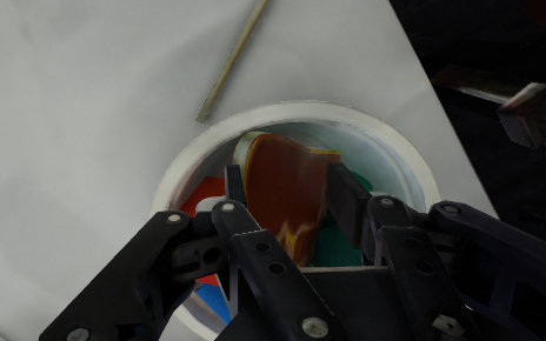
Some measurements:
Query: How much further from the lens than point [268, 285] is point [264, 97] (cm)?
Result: 13.7 cm, approximately.
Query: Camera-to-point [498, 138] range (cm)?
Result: 115.6 cm, roughly.
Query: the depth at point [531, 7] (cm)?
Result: I'd estimate 24.4 cm.
